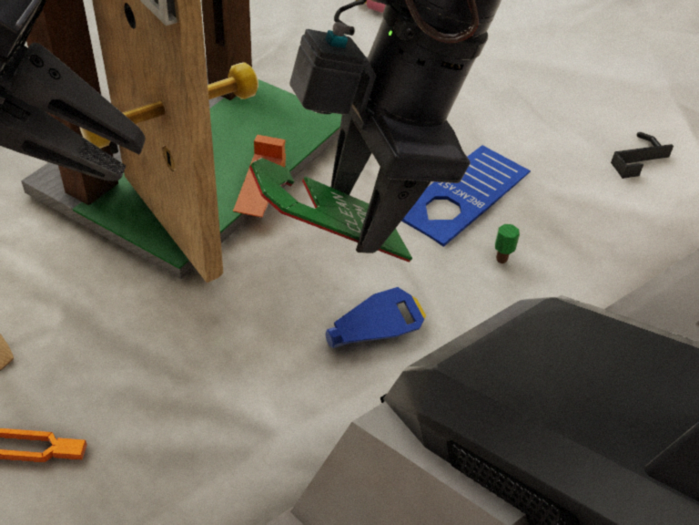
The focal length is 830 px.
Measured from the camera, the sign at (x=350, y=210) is 54 centimeters away.
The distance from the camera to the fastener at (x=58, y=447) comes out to 55 centimeters.
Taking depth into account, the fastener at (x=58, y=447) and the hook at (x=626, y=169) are 55 centimeters apart.
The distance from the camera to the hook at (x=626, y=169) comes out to 78 centimeters.
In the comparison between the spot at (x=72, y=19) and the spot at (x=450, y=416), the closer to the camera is the spot at (x=450, y=416).
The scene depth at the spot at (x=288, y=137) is 78 centimeters.
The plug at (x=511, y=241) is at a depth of 67 centimeters.
